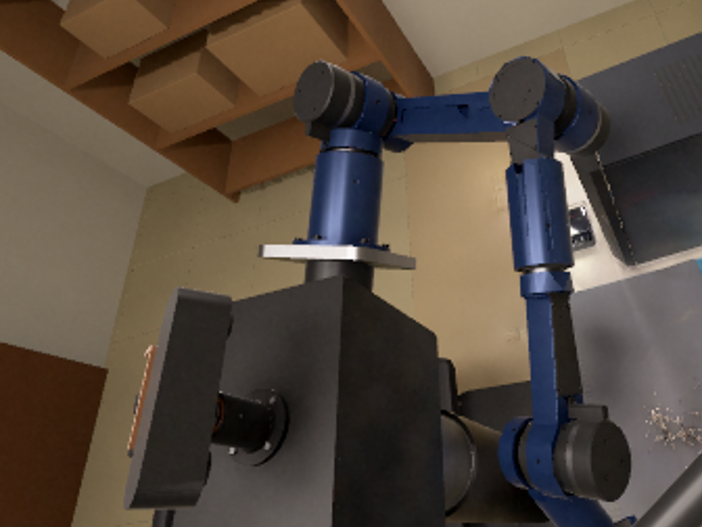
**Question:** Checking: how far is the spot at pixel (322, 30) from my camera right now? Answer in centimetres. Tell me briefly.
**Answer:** The spot at pixel (322, 30) sits 200.2 cm from the camera.

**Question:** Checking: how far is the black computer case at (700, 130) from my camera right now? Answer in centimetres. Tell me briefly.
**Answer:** The black computer case at (700, 130) sits 64.7 cm from the camera.

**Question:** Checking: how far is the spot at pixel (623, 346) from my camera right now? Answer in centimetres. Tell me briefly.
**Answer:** The spot at pixel (623, 346) sits 94.1 cm from the camera.

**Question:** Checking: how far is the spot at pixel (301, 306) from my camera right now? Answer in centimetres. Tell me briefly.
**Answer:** The spot at pixel (301, 306) sits 63.1 cm from the camera.

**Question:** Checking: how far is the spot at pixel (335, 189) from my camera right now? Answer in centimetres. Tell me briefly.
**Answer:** The spot at pixel (335, 189) sits 72.2 cm from the camera.

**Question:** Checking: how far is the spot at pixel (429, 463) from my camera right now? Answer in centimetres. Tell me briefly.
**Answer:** The spot at pixel (429, 463) sits 69.6 cm from the camera.

